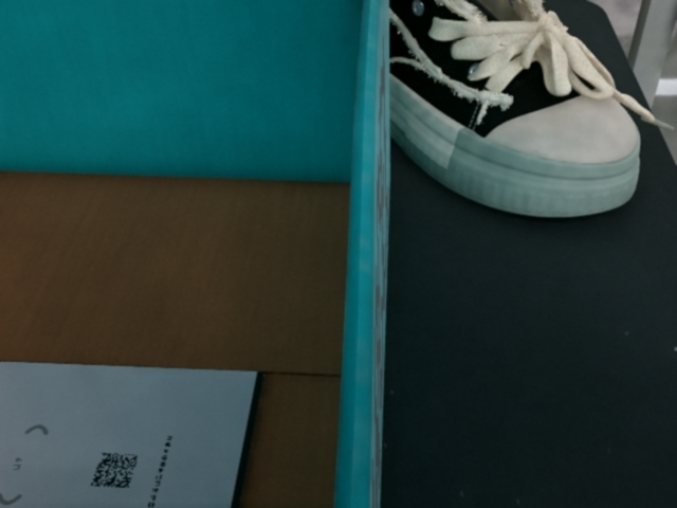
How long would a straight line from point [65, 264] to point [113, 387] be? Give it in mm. ~90 millimetres
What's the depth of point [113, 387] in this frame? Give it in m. ~0.344 metres
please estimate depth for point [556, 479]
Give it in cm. ~31.6 centimetres
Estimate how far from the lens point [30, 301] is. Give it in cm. ~38.6 centimetres
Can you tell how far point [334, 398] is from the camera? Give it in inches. ~13.5 inches
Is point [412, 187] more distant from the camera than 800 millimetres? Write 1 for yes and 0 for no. 0
